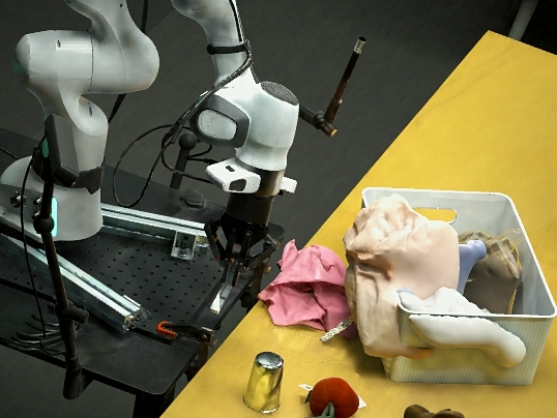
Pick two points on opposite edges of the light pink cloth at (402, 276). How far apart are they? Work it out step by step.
Real size ≈ 20.0 cm
Opposite edges: (345, 276), (458, 276)
Size in pixels = 458 − 345 = 113 px
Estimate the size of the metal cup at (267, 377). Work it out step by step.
Real size ≈ 10.6 cm
Opposite edges: (257, 412), (275, 353)
Size in pixels = √((275 − 257)² + (412 − 353)²) = 62 px
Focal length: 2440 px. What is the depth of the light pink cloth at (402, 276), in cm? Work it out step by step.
Depth = focal length × real size / size in pixels = 2440 × 20.0 / 113 = 431.9 cm
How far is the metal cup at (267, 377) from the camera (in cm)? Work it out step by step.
Depth = focal length × real size / size in pixels = 2440 × 10.6 / 62 = 417.2 cm
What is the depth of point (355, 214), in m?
4.73
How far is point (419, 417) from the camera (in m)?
4.16
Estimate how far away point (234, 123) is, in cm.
407.6
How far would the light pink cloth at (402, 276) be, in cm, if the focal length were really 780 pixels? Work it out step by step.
Depth = focal length × real size / size in pixels = 780 × 20.0 / 113 = 138.1 cm
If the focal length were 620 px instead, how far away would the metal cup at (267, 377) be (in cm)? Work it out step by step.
Depth = focal length × real size / size in pixels = 620 × 10.6 / 62 = 106.0 cm
